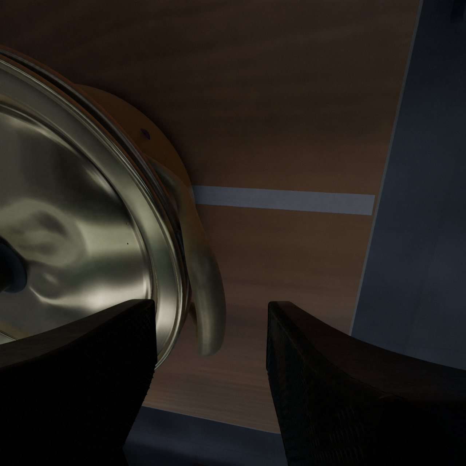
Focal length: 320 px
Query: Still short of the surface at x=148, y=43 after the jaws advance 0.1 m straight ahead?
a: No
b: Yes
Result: a: No
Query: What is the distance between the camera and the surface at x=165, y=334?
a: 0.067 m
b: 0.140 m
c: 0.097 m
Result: b: 0.140 m
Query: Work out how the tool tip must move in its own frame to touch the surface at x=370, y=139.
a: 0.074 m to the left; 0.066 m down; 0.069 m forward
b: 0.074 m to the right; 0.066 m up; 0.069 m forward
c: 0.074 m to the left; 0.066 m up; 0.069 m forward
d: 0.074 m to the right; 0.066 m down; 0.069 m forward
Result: b: 0.074 m to the right; 0.066 m up; 0.069 m forward
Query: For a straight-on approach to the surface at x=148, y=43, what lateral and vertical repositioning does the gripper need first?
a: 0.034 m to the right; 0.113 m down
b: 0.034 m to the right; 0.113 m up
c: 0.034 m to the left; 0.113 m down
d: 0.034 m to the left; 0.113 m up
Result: d: 0.034 m to the left; 0.113 m up
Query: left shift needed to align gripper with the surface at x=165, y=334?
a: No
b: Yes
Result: b: Yes
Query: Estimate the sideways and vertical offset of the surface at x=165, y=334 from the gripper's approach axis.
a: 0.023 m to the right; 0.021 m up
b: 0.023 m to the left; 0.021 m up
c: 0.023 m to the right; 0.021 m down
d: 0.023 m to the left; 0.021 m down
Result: d: 0.023 m to the left; 0.021 m down
